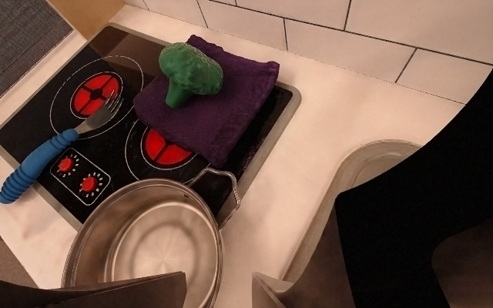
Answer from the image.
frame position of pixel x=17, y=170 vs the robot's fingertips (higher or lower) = higher
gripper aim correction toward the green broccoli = left: 23 millimetres; up: 94 millimetres
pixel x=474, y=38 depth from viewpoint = 130 millimetres
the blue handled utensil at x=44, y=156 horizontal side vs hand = left
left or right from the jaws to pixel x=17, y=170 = left
